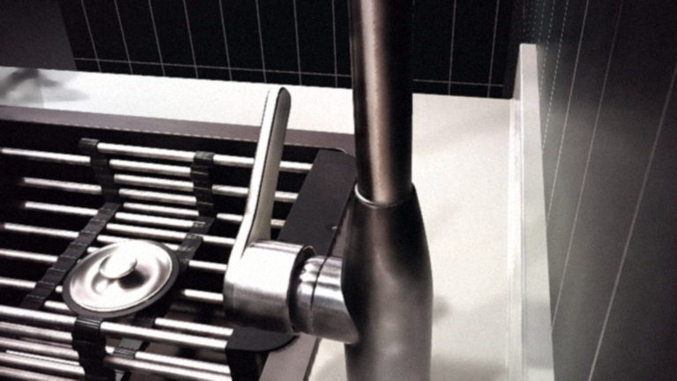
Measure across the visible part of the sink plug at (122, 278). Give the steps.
Real size: about 9.0 cm
Opposite edges: (62, 299), (179, 260)
Apparent size = sqrt((179 - 62)^2 + (299 - 260)^2) = 123 px
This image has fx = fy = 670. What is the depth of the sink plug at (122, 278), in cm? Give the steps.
Depth = focal length * real size / apparent size = 670 * 9.0 / 123 = 49.0 cm
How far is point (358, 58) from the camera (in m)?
0.224
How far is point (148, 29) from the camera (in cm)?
140.6
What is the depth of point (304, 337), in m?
0.381
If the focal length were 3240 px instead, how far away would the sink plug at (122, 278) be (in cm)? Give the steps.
Depth = focal length * real size / apparent size = 3240 * 9.0 / 123 = 237.1 cm
